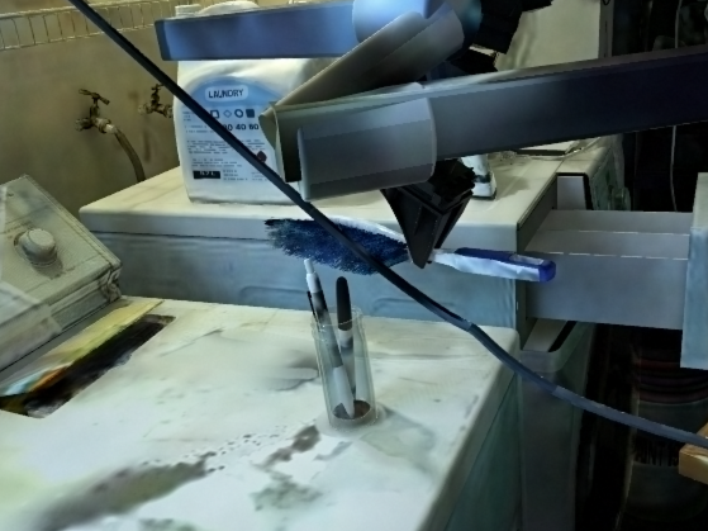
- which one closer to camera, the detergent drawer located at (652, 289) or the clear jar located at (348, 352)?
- the clear jar
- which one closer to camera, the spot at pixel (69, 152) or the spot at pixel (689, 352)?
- the spot at pixel (689, 352)
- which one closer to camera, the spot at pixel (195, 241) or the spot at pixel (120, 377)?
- the spot at pixel (120, 377)
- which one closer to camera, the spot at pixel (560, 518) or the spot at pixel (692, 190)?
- the spot at pixel (560, 518)
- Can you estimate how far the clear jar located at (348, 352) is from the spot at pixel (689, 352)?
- 41.8cm
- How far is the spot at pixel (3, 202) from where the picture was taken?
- 92.5cm
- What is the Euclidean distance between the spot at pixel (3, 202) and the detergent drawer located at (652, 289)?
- 76.9cm
